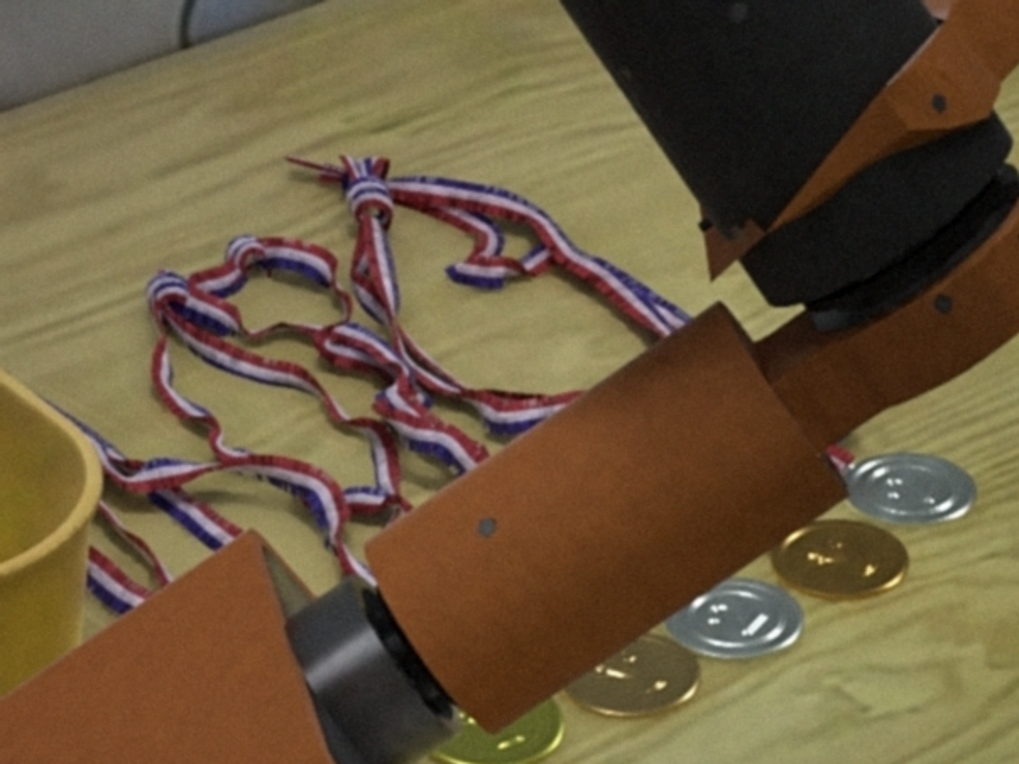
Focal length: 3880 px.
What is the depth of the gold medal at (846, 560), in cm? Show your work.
True size ≈ 3.7 cm
Edge pixels: (770, 560), (908, 560)
Size in pixels = 908 − 770 = 138 px
Depth = focal length × true size ÷ size in pixels = 3880 × 3.7 ÷ 138 = 104.0 cm
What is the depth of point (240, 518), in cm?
106.6
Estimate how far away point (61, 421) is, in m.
0.99
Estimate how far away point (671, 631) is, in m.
1.02
